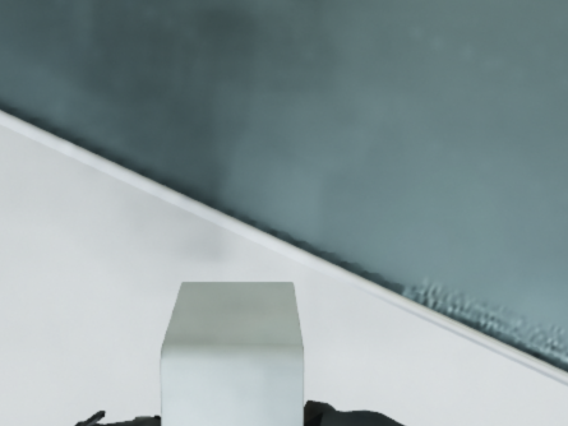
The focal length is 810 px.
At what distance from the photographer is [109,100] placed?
0.650 feet

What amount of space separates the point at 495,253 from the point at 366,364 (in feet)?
0.138

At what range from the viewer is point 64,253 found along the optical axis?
0.201m

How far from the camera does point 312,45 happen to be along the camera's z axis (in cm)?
19.4

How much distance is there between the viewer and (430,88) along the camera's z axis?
0.642ft

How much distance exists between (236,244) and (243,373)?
0.268 ft

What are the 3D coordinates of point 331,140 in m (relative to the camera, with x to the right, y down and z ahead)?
(0.011, -0.018, 0.199)

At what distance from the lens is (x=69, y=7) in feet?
0.635

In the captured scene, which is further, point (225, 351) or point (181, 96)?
point (181, 96)

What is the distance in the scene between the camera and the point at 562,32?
192 mm

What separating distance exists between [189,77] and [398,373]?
9.0cm

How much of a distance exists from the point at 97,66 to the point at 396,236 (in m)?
0.085

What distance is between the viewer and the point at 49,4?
0.635 feet

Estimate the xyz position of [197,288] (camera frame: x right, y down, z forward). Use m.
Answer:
(-0.016, 0.014, 0.148)

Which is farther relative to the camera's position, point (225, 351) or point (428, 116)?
point (428, 116)

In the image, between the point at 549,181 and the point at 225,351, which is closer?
the point at 225,351

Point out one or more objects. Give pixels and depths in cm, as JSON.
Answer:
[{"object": "light grey block", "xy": [244, 385], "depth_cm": 12.0}]

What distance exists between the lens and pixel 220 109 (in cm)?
19.8
